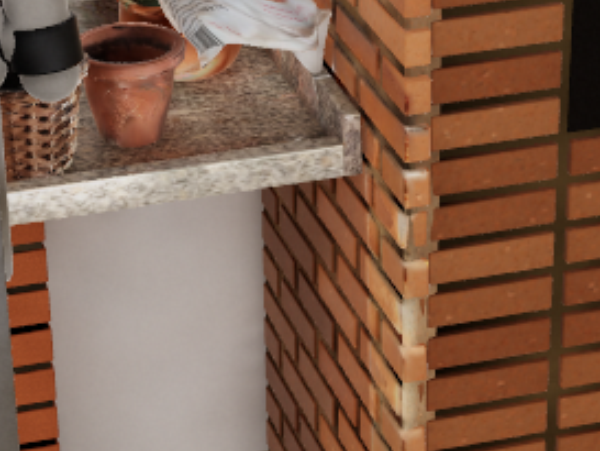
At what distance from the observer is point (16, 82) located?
3.56 metres

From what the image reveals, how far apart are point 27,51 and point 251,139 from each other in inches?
24.67

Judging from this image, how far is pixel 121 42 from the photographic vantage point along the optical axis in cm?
363.1

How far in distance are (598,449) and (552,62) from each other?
679 mm

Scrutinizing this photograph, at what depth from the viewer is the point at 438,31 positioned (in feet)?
10.84

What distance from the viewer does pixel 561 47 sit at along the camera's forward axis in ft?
11.11

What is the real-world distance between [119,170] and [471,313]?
562 millimetres

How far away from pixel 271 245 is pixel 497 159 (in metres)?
0.84

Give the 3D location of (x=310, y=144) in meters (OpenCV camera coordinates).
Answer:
(0.016, -0.121, 3.539)

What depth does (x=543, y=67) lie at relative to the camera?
3378 mm

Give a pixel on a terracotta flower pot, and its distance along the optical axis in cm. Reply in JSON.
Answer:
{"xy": [152, 60], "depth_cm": 350.0}

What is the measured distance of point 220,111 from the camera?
12.138 ft

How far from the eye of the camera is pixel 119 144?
3.58m

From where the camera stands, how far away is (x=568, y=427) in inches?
145.47

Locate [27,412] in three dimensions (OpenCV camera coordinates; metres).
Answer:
(-0.437, 0.300, 3.797)
